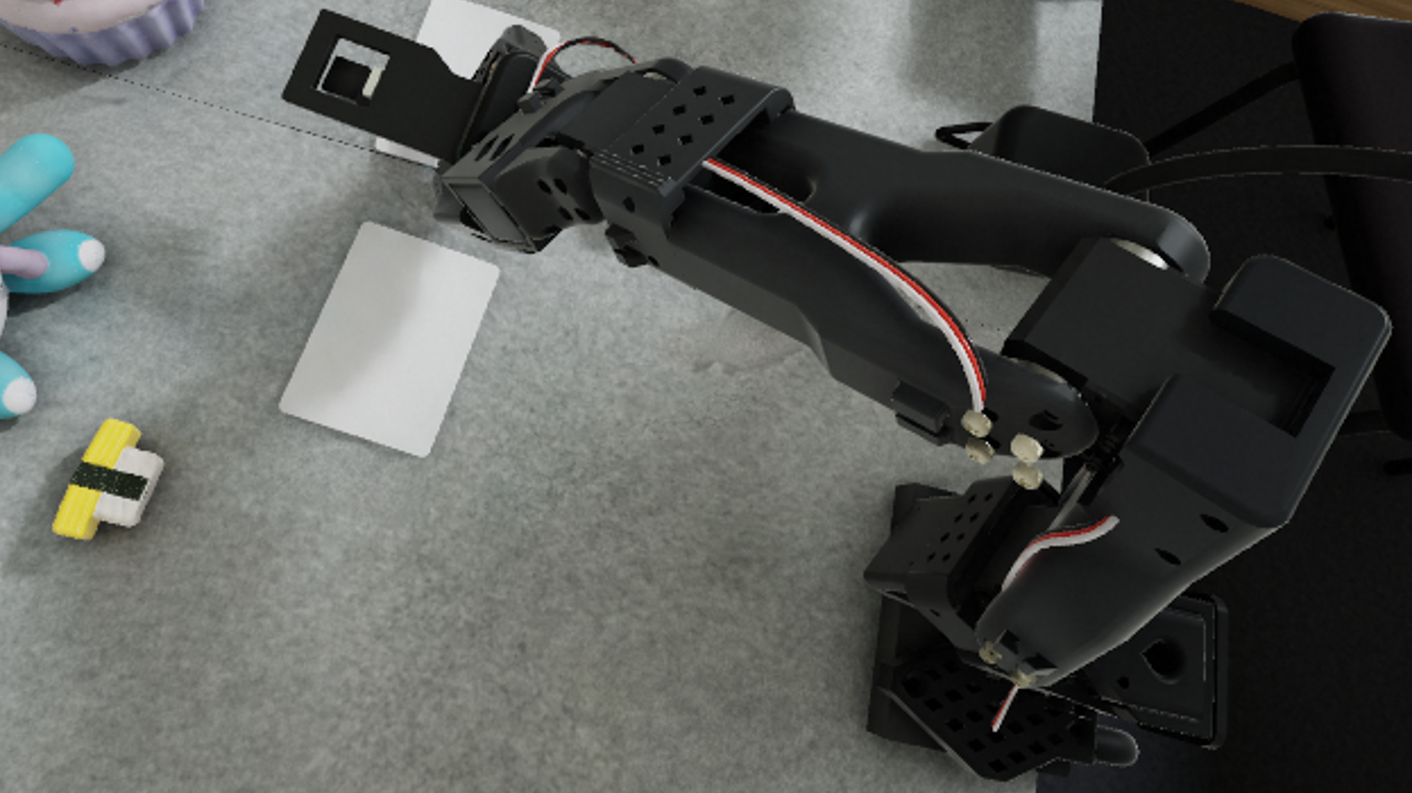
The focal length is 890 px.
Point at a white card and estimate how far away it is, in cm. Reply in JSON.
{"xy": [384, 318], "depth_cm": 37.2}
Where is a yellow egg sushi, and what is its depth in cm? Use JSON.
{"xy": [96, 481], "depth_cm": 31.7}
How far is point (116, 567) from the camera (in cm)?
33.0
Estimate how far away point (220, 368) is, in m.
0.357
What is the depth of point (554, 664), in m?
0.347
